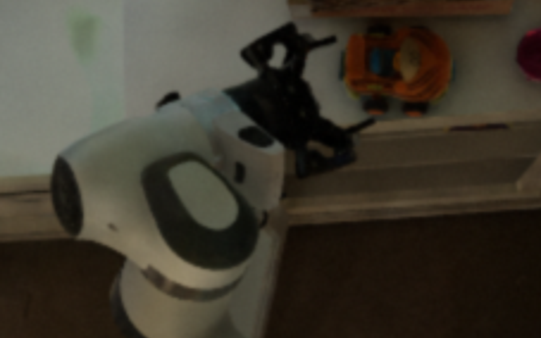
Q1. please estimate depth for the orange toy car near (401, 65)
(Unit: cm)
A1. 111.2

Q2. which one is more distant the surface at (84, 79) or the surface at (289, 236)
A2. surface at (289, 236)

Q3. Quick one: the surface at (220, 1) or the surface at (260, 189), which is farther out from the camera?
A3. surface at (220, 1)

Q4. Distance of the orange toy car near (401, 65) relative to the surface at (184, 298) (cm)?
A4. 39.0

